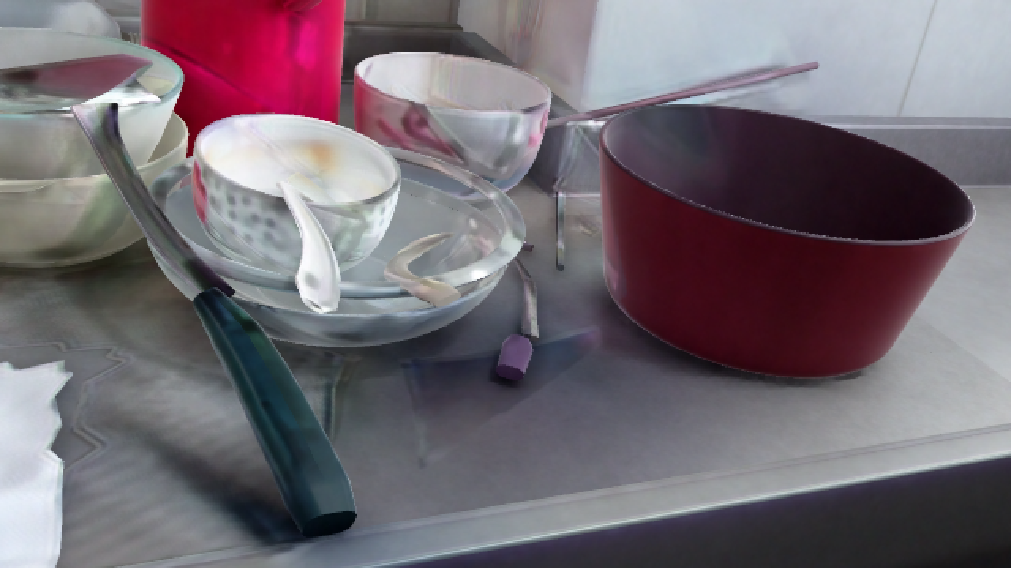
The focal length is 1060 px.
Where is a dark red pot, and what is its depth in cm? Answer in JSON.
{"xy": [689, 221], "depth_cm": 52.2}
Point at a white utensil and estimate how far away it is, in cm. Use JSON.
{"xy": [319, 270], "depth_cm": 46.3}
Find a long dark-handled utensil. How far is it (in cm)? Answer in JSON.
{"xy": [286, 436], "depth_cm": 40.7}
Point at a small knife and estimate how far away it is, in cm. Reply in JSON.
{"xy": [515, 365], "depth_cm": 51.8}
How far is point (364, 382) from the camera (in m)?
0.50
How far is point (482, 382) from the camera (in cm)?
51.8
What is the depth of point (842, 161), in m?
0.67
